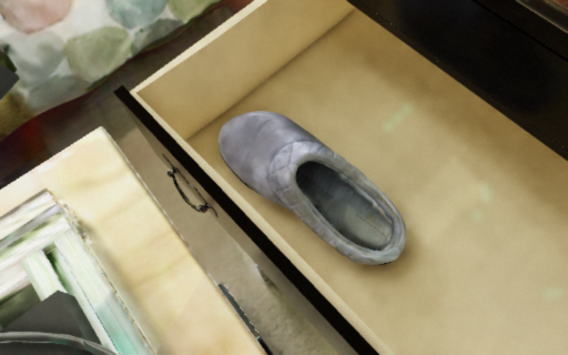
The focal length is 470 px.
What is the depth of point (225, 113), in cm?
64.4
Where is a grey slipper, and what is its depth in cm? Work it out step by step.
Position in the image: (272, 140)
Opposite edges: (226, 122), (402, 249)
Span in pixels = √((402 − 226)² + (249 − 122)²) = 217 px
Real span ≈ 25.7 cm
Depth = focal length × real span ÷ span in pixels = 470 × 25.7 ÷ 217 = 55.7 cm
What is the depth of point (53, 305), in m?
0.272
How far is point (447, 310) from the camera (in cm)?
52.0
